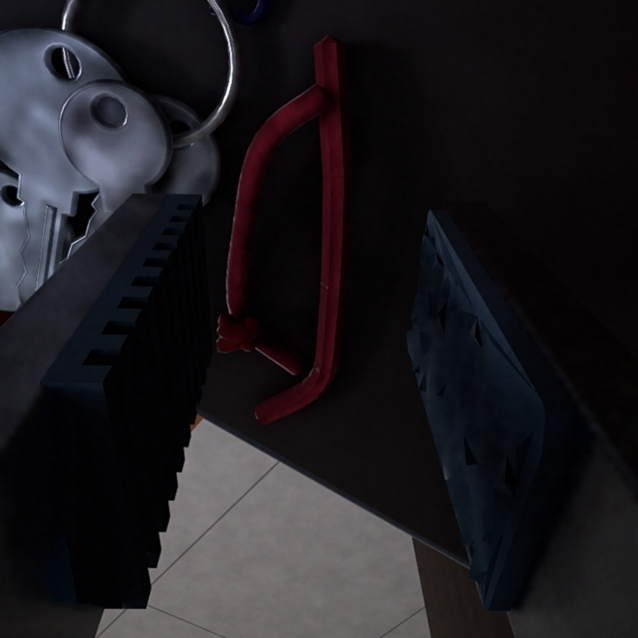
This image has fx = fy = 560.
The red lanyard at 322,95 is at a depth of 0.096 metres.
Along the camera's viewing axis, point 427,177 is 0.113 metres out.
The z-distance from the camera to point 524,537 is 0.042 metres.
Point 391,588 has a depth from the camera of 1.404 metres.
